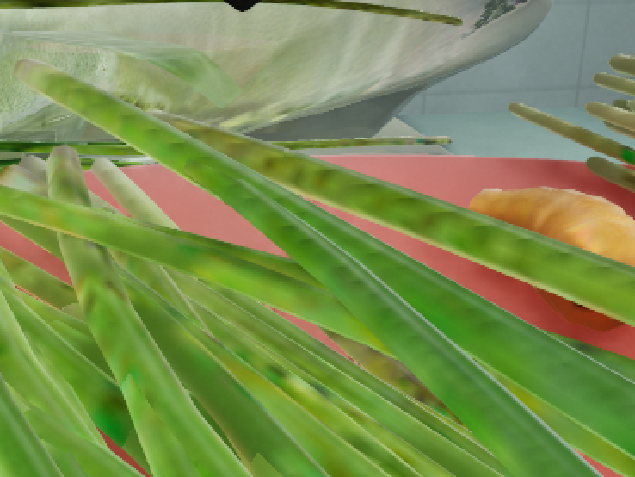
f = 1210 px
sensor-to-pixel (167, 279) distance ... 6 inches
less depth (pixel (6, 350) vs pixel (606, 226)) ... pixel (6, 350)
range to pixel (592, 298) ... 4 inches
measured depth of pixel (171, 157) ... 6 inches
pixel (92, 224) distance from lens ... 6 inches
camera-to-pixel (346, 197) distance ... 6 inches
